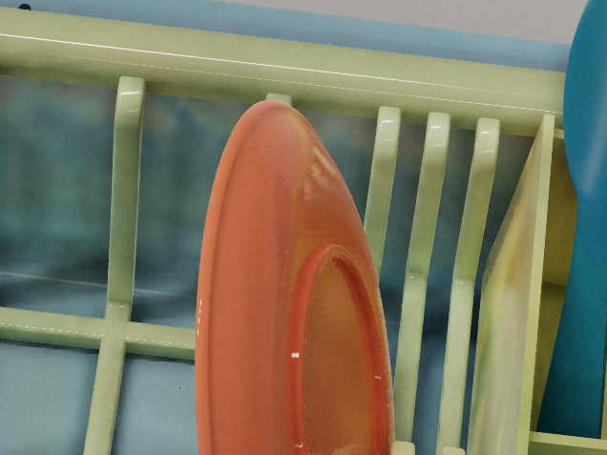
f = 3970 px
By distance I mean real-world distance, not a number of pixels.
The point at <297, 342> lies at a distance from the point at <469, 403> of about 11cm.
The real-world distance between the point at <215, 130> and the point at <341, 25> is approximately 3cm.
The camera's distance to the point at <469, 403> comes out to 71cm.
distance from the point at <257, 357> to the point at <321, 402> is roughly 3cm
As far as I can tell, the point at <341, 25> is 68cm from the camera.
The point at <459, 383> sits 68cm from the camera.
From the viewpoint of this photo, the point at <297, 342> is 61cm away.
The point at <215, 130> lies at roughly 68cm from the camera.
